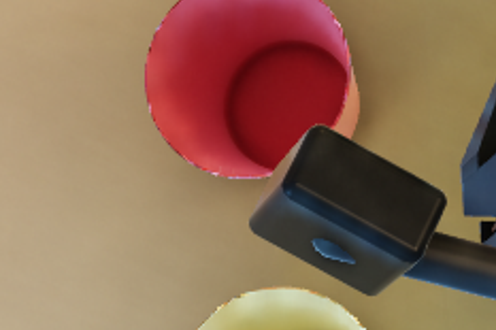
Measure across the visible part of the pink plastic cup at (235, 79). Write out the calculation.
Real span ≈ 7.6 cm
Edge pixels: (153, 119), (342, 29)
Span in the image = √((342 - 153)² + (119 - 29)²) = 209 px
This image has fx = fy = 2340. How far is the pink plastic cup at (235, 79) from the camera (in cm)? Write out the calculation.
Depth = focal length · real span / span in the image = 2340 · 7.6 / 209 = 85.1 cm
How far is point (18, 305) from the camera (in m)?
0.924
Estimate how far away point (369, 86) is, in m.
0.923
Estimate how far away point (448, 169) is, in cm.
91.3
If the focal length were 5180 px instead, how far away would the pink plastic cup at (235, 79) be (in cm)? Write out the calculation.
Depth = focal length · real span / span in the image = 5180 · 7.6 / 209 = 188.4 cm
